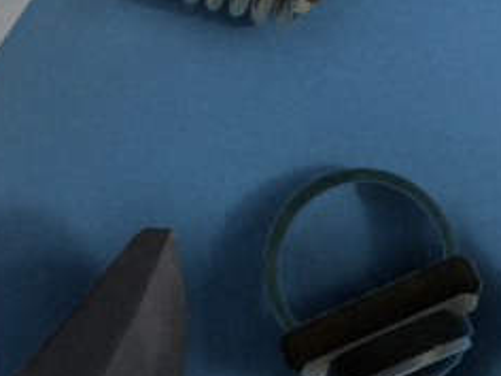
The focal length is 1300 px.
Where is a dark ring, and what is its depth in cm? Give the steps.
Position in the image: (395, 351)
Edges: (274, 310), (471, 259)
Span in the image = √((471 − 274)² + (310 − 259)²) = 203 px
True span ≈ 2.0 cm
Distance = focal length × true span ÷ span in the image = 1300 × 2.0 ÷ 203 = 12.8 cm
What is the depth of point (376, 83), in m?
0.133
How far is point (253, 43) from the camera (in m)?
0.132
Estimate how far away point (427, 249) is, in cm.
13.4
